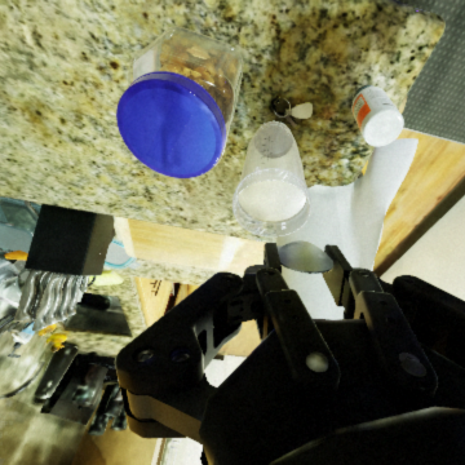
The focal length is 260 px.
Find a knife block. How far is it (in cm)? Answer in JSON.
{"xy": [72, 249], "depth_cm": 64.1}
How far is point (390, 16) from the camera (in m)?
0.340
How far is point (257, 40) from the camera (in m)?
0.364
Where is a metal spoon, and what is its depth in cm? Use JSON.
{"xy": [309, 262], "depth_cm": 13.5}
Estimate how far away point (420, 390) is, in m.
0.064
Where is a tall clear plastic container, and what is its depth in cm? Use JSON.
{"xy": [268, 162], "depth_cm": 33.6}
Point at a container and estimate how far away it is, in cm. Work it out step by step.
Location: (167, 52)
Edges: (152, 41), (233, 113)
Size in pixels = √((233 − 152)² + (113 − 41)²) = 108 px
Physical size ≈ 11.7 cm
Depth = focal length × physical size / size in pixels = 260 × 11.7 / 108 = 28.2 cm
